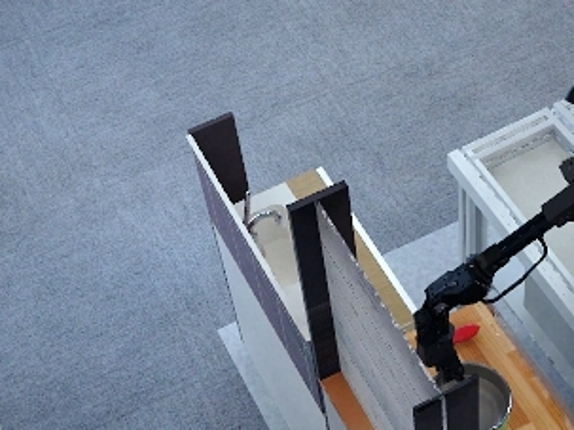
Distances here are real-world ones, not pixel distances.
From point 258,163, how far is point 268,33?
44.2cm

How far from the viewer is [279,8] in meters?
3.353

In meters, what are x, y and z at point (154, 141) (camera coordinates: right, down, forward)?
(-0.322, -0.179, 3.111)

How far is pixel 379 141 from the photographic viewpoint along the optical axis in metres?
3.028

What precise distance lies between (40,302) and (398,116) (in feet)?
3.105

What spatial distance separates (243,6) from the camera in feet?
11.070

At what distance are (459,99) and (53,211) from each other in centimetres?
99.8

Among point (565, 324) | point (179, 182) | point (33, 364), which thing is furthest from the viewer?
point (179, 182)

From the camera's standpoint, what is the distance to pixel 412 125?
304.6 centimetres

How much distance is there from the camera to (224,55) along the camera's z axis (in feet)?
10.719

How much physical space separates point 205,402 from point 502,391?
2.962 feet

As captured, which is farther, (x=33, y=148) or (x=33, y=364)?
(x=33, y=148)

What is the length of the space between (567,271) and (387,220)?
84.6 centimetres

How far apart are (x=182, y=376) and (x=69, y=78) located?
97.2 cm

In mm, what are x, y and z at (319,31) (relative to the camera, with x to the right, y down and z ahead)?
(82, -469, 3283)

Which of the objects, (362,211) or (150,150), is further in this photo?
(150,150)

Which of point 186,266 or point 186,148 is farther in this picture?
point 186,148

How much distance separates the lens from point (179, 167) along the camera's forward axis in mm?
3049

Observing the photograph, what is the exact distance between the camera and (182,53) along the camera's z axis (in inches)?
129.50

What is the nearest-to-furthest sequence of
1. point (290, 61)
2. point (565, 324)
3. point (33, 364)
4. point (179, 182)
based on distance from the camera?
1. point (565, 324)
2. point (33, 364)
3. point (179, 182)
4. point (290, 61)

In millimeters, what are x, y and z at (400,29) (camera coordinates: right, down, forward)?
(286, -468, 3253)

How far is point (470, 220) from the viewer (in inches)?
92.63

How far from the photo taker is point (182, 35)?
3334mm
